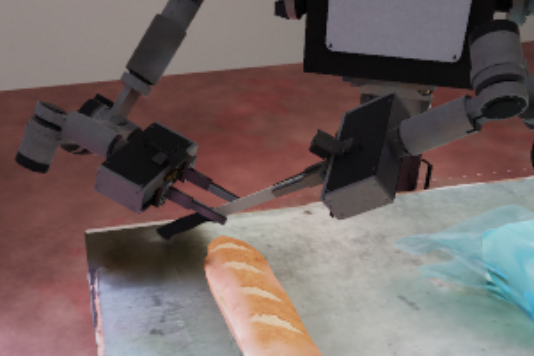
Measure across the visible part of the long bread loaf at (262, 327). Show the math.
True span ≈ 10.5 cm
Edge pixels: (236, 343), (295, 308)
Span in the image = √((295 − 236)² + (343 − 308)²) = 69 px
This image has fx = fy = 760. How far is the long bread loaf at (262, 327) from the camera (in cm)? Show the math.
Distance = focal length × true span ÷ span in the image = 760 × 10.5 ÷ 69 = 115.7 cm
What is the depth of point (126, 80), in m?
1.385
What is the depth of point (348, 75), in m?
1.271
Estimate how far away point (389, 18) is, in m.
1.192
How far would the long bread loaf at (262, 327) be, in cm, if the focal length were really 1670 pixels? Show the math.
Distance = focal length × true span ÷ span in the image = 1670 × 10.5 ÷ 69 = 254.1 cm
